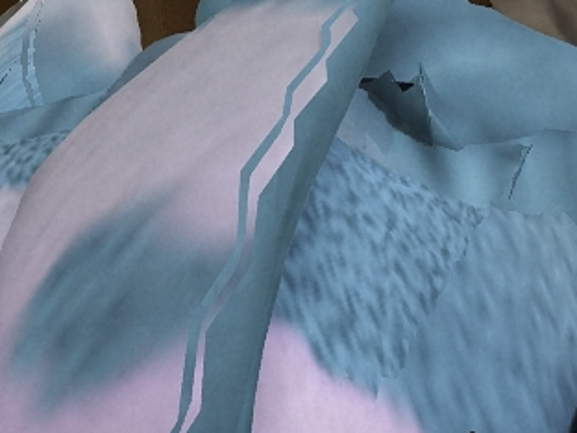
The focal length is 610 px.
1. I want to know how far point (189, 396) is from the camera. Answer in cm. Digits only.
5.1
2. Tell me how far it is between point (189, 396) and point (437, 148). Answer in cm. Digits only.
7.0
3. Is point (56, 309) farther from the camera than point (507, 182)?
no
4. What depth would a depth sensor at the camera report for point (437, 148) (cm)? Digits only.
10.4
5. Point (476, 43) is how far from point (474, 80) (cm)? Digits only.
0.8
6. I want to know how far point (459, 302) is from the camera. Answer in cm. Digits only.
9.0
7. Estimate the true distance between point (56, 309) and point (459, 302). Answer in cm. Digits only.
5.9
